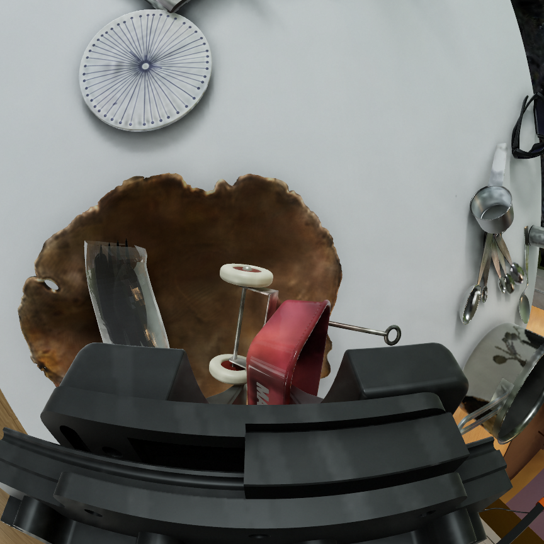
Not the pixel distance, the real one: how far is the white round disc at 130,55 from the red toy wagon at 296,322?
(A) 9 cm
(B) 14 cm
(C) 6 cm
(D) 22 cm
(D)
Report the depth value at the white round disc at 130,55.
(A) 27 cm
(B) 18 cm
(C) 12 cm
(B)
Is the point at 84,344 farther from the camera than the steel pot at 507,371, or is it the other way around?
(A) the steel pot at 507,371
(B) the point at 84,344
(A)
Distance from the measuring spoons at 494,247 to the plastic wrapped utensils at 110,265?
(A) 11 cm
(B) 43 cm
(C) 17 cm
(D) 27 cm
(B)
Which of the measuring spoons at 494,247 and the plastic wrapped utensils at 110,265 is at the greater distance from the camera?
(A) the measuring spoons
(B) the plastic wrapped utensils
(A)
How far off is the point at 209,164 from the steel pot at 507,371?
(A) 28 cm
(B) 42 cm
(B)
